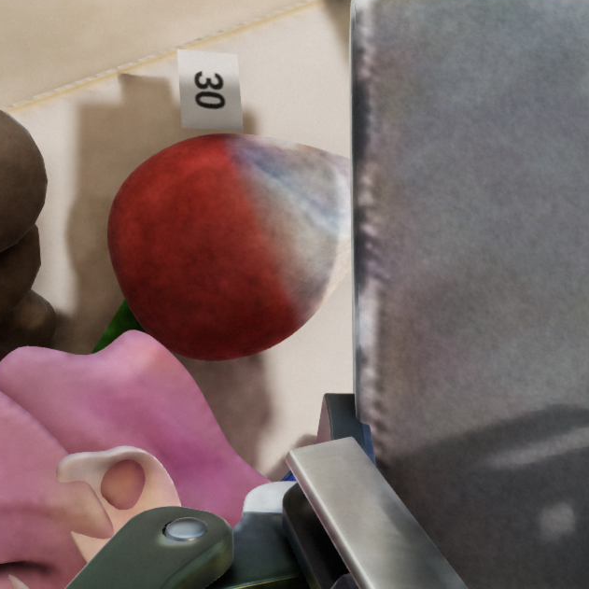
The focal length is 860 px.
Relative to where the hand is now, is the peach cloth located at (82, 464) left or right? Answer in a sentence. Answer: The peach cloth located at (82, 464) lies to the gripper's left.
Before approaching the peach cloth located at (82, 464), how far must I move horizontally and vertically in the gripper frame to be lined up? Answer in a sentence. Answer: The gripper should go 0.09 metres to the left and 0.03 metres down.
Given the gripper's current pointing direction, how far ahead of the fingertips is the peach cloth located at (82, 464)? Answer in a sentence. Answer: The forward distance from the fingertips along the gripper's pointing direction to the peach cloth located at (82, 464) is 0.04 metres.
